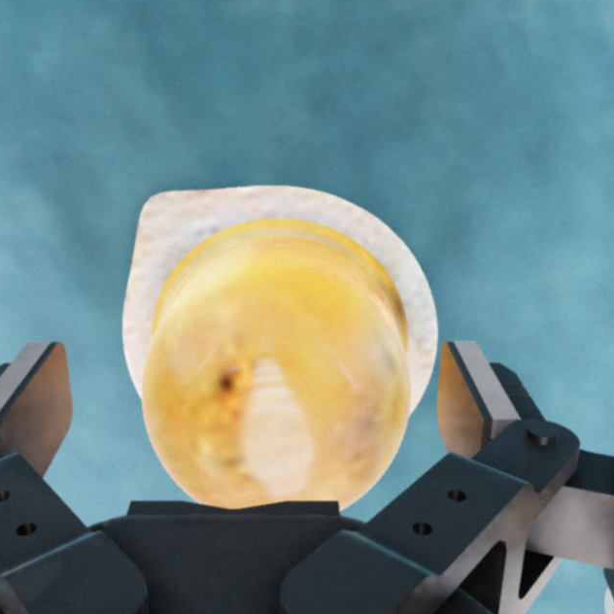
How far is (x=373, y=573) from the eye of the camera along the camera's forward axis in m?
0.081

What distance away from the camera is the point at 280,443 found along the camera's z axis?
0.153 meters

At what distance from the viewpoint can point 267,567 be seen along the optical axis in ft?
0.307

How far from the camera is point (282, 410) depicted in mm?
150

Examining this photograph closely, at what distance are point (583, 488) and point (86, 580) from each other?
78 mm

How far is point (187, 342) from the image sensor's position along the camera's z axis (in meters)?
0.154

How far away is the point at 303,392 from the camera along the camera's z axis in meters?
0.149

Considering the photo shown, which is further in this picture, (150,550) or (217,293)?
(217,293)

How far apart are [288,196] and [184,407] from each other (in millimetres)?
66

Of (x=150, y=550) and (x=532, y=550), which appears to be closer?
(x=150, y=550)

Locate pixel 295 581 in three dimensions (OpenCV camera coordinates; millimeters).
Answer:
(-1, 30, 80)

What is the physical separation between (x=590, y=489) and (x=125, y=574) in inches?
2.96

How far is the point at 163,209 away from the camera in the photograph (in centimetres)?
19.1

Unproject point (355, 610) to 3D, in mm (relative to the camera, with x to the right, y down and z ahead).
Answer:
(5, 32, 76)

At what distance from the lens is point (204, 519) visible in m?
0.103

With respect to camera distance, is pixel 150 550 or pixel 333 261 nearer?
pixel 150 550
